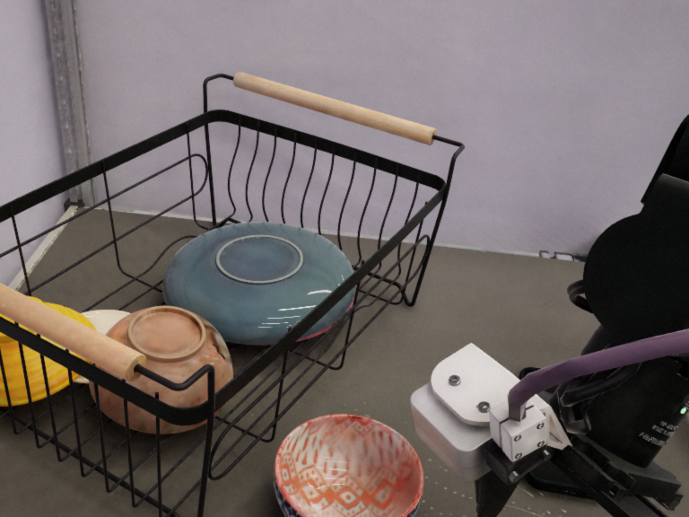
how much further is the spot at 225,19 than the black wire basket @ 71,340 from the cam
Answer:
~0.455 m
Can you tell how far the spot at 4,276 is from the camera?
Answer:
~0.868 m
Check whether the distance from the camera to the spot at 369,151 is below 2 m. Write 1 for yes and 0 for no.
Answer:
1
